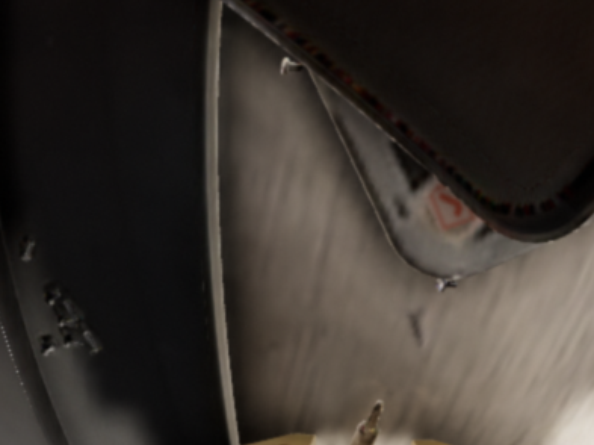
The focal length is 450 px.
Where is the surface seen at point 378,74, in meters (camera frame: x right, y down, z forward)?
(0.010, -0.018, 0.054)

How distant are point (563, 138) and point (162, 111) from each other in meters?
0.06

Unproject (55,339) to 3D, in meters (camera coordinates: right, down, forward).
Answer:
(-0.048, 0.022, 0.079)

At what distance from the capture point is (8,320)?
7.4 cm

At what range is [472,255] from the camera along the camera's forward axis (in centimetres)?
6.1

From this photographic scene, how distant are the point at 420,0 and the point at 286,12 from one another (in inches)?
0.66

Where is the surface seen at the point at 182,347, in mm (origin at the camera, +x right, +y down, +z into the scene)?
(-20, 21, 74)

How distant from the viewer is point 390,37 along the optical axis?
0.172 ft

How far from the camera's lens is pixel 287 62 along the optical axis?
63 millimetres

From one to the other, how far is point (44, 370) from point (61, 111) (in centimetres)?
5.3

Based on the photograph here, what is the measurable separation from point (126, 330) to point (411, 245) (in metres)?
0.05

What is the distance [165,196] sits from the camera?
0.07 meters

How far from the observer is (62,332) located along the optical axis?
7.8 cm

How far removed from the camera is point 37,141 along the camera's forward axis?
67 mm

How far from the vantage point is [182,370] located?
7.6 cm

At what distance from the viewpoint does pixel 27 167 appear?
0.07m
